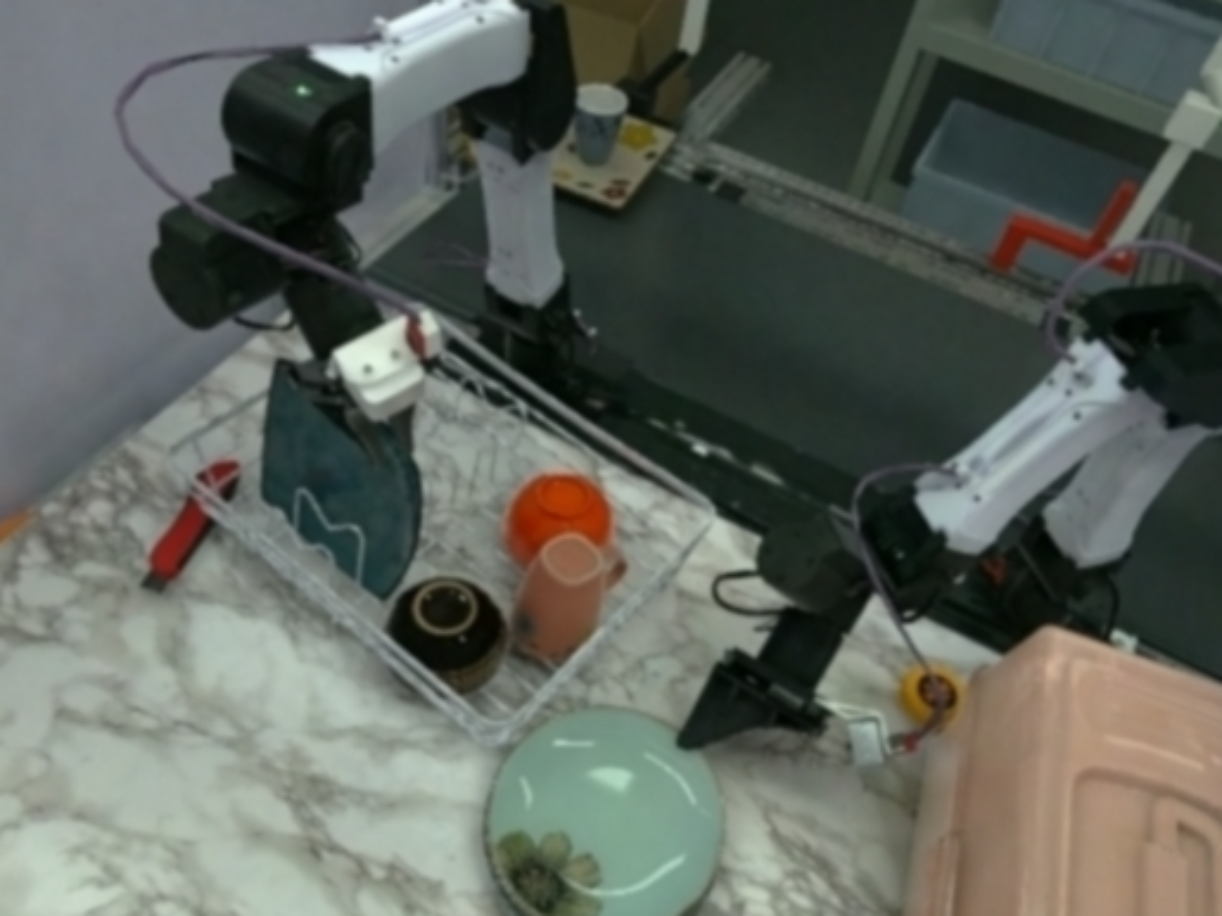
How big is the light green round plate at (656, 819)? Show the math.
Actual size ≈ 19.6 cm
Opposite edges: (519, 738), (690, 908)
Apparent size = √((690 − 519)² + (908 − 738)²) = 241 px
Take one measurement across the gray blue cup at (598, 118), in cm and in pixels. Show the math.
Actual size ≈ 10.8 cm
Opposite edges: (587, 165), (606, 85)
Apparent size = √((606 − 587)² + (165 − 85)²) = 82 px
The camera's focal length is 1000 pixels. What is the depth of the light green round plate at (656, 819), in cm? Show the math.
Distance from the camera = focal length × actual size / apparent size = 1000 × 19.6 / 241 = 81.3 cm
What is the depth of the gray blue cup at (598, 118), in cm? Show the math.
Distance from the camera = focal length × actual size / apparent size = 1000 × 10.8 / 82 = 131.7 cm
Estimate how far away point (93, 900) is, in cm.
75.8
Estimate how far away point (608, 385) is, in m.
1.151
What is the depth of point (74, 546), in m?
0.942
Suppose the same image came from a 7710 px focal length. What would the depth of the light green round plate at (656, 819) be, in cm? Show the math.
Distance from the camera = focal length × actual size / apparent size = 7710 × 19.6 / 241 = 627.0 cm
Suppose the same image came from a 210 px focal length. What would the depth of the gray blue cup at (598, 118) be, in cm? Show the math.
Distance from the camera = focal length × actual size / apparent size = 210 × 10.8 / 82 = 27.7 cm
